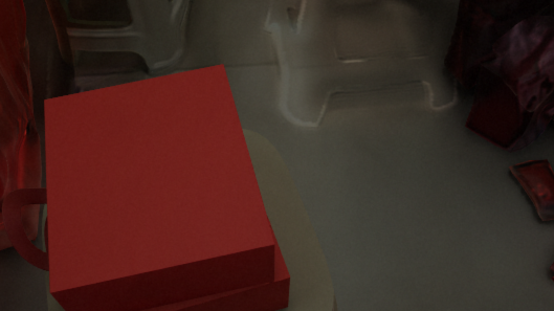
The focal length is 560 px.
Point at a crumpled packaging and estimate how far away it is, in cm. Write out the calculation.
Pixel: (511, 97)
Opposite edges: (503, 149), (534, 15)
Span in the image = √((534 − 503)² + (149 − 15)²) = 138 px
True span ≈ 21.0 cm
Depth = focal length × true span / span in the image = 560 × 21.0 / 138 = 85.2 cm
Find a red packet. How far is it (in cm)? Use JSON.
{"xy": [544, 197], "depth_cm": 78.2}
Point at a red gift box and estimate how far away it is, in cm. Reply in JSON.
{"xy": [255, 302], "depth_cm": 41.1}
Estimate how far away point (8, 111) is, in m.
0.716
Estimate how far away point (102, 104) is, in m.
0.418
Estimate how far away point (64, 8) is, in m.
0.912
